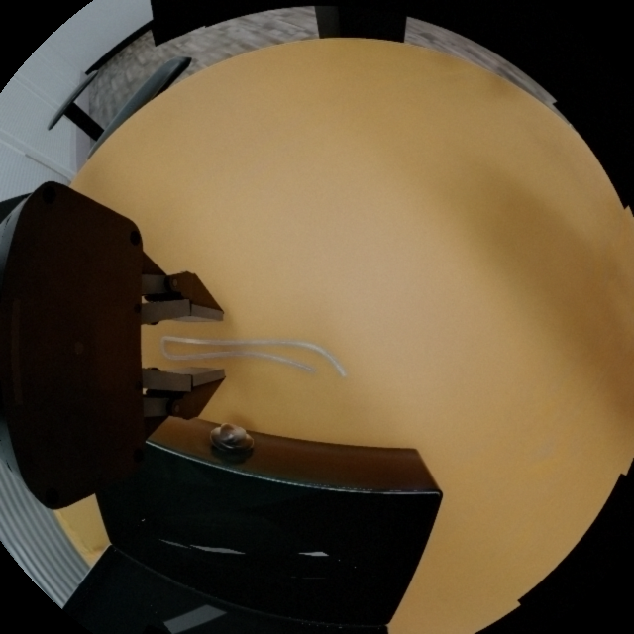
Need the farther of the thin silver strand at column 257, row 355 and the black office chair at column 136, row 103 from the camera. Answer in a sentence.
The black office chair sits farther back.
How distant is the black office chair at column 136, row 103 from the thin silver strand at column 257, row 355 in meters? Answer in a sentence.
The distance is about 0.438 m.
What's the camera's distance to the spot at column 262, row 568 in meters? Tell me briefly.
Looks like 0.157 m.
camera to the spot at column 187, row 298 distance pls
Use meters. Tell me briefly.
0.123 m or so.
